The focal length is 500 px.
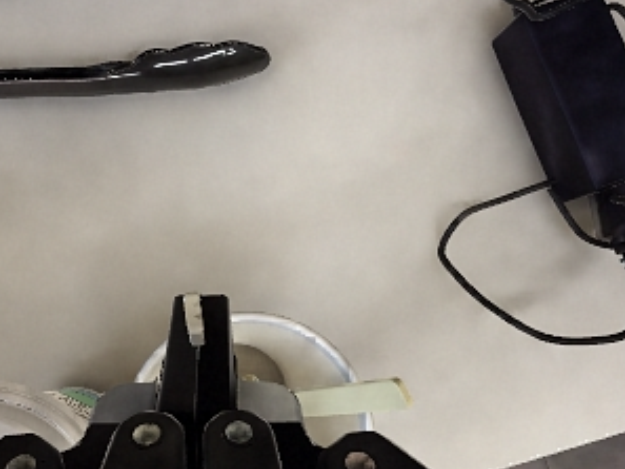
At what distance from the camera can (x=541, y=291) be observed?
1.053 ft

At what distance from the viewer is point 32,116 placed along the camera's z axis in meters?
0.28

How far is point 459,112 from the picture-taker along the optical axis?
33.0 centimetres

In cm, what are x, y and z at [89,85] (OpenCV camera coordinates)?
(-12.8, -8.5, 27.2)

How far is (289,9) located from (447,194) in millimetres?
149

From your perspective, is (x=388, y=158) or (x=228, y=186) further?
(x=388, y=158)

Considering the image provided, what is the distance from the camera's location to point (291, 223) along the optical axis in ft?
0.98

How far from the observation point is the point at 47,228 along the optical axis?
0.895 feet

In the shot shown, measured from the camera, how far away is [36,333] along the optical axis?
10.34 inches

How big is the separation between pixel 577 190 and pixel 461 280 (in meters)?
0.08

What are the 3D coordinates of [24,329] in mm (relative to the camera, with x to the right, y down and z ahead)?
(-167, 55, 262)

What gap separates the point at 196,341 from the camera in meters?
0.10

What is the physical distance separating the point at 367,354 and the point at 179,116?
180 mm

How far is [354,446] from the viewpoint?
0.256ft

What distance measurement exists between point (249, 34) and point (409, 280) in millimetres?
178

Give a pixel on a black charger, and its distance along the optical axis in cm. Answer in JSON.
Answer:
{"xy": [550, 70], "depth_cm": 30.4}

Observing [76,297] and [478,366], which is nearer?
[76,297]

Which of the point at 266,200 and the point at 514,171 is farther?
the point at 514,171
